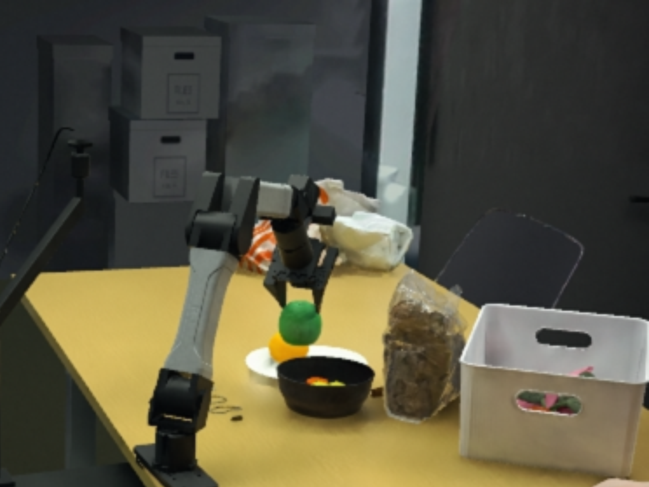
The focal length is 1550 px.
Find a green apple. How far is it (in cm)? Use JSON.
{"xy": [304, 329], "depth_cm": 277.0}
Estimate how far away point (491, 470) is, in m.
2.439
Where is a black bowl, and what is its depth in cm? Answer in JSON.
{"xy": [295, 395], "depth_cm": 262.9}
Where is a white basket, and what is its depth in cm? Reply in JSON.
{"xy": [623, 363], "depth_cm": 273.6}
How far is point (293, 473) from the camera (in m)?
2.403
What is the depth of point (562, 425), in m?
2.417
